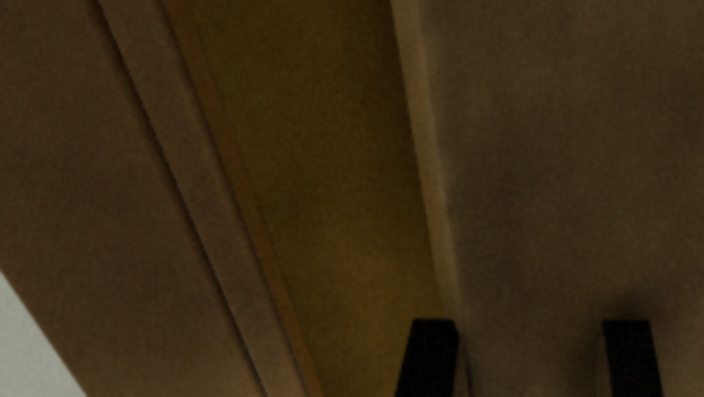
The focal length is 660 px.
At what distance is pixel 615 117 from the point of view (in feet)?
0.223

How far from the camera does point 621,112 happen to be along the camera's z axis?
0.068m

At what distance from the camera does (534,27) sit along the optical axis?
61 millimetres

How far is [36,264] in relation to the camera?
8.7cm

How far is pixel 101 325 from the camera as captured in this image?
0.093 meters

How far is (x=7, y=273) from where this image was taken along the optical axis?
87mm

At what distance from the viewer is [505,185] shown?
0.232 ft

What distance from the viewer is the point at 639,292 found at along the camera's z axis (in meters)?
0.084

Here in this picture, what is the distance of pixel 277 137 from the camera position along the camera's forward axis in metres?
0.103
